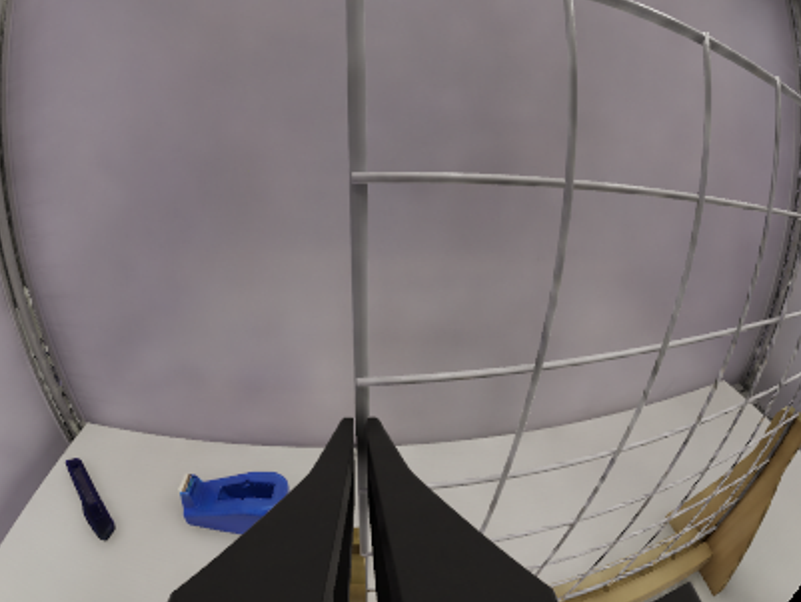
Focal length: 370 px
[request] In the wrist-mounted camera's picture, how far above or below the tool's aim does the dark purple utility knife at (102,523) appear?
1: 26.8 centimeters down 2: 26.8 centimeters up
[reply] 1
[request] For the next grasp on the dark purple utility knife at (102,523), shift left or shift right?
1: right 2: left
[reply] 2
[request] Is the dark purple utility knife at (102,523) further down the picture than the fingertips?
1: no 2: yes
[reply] 2
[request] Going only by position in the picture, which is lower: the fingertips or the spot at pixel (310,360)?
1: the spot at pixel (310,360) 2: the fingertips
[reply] 2
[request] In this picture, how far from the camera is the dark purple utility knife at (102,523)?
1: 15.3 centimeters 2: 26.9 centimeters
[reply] 2
